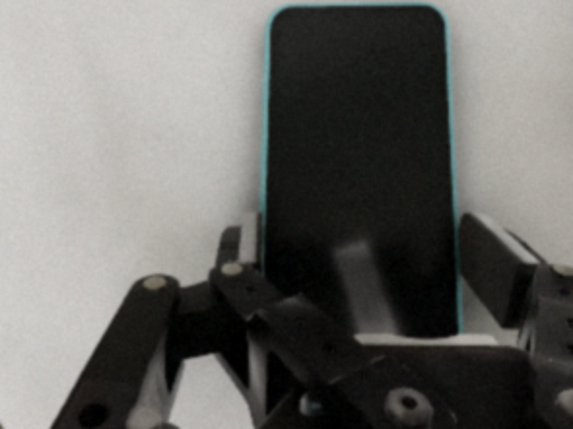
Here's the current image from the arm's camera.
Prompt: i need the depth for point <406, 301>
Report lengths in centimeters.
Response: 16.0 centimeters

Prompt: Roughly how far is point <86, 412> from point <305, 420> in the actual scene? Report lengths in centimeters.
Response: 3.7 centimeters

Prompt: How far is point <86, 412> from where the picture was taken? Report lengths in centimeters.
Response: 7.5 centimeters

Prompt: Camera-to-point <286, 0> range? Report lengths in centimeters.
Response: 18.5 centimeters

Prompt: Depth of point <529, 193> from the viewer? Report lengths in centimeters.
Response: 17.9 centimeters

Prompt: What distance is point <257, 4> from the camera at? Report lengths in centimeters.
Response: 18.4 centimeters

Prompt: Judge whether point <32, 354> lies more than 30 centimeters away from the camera.
Response: No

Prompt: Tell me the distance from the camera to point <305, 420>. Report lengths in centimeters.
Response: 7.7 centimeters

